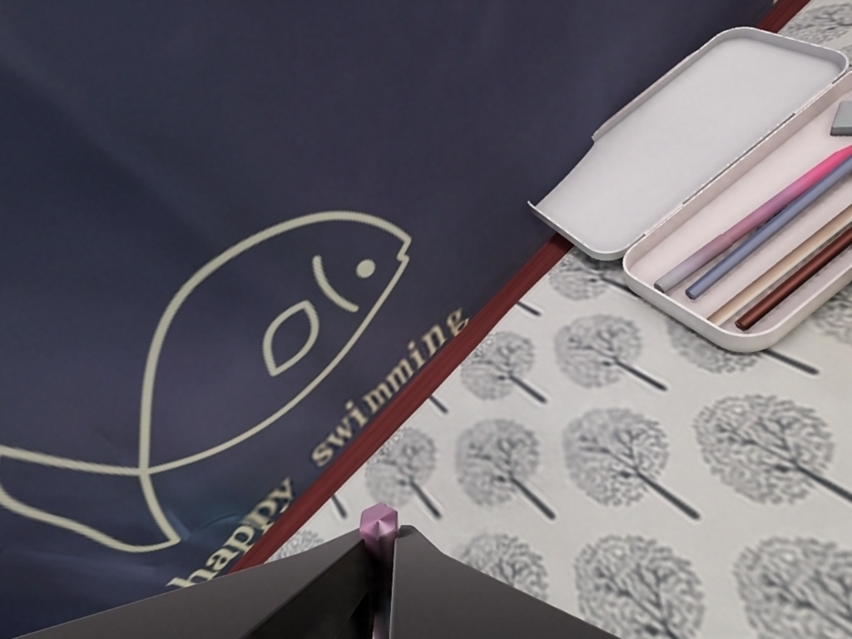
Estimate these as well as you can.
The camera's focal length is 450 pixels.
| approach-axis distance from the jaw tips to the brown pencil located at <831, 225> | 14.3 cm. |
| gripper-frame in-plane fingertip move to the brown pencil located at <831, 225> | Right: 22.1 cm, up: 9.2 cm. |
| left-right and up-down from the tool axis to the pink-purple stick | Right: 21.0 cm, up: 10.8 cm. |
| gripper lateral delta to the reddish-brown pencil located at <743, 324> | Right: 16.9 cm. |
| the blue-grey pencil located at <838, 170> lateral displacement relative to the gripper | Right: 23.4 cm. |
